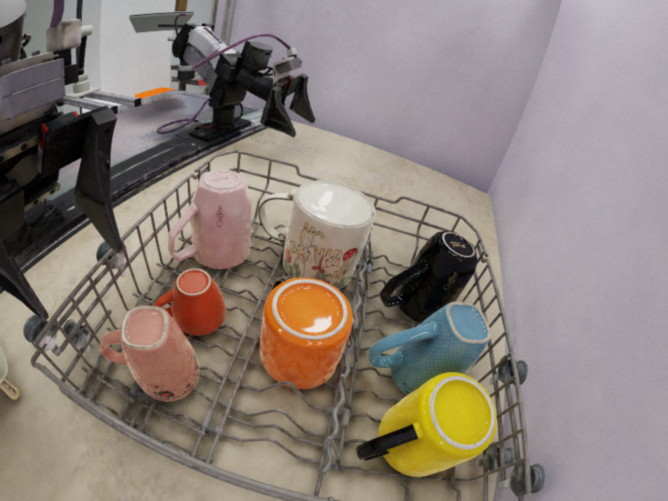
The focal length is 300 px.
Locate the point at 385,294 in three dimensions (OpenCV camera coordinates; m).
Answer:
(0.064, 0.055, 0.372)

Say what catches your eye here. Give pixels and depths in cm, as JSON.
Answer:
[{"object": "salmon pink cup", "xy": [146, 327], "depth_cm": 21.0}, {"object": "yellow cup", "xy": [434, 444], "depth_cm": 19.4}, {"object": "small red orange cup", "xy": [199, 315], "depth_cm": 29.2}, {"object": "grey dish rack", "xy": [517, 371], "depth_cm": 25.2}, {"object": "large white cup", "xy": [337, 250], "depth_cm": 35.2}, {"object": "blue cup", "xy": [459, 334], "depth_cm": 25.7}]

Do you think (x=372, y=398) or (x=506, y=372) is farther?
(x=372, y=398)

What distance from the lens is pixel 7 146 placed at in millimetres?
103

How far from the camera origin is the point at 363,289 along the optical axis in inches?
17.23

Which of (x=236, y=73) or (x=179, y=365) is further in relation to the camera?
(x=236, y=73)

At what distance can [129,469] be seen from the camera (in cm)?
18.7

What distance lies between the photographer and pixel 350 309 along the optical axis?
28.5 cm

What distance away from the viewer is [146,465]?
19.7 cm

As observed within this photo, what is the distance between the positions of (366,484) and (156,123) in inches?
39.36

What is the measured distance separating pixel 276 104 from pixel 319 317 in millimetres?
512

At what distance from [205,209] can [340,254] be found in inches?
6.61

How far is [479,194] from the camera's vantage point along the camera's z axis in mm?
824

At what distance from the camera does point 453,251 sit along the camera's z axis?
338mm

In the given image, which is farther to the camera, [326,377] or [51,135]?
[326,377]

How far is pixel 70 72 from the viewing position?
0.347 ft

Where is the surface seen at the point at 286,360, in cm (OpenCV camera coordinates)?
(-4.3, 10.0, 26.2)

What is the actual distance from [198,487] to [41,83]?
322mm
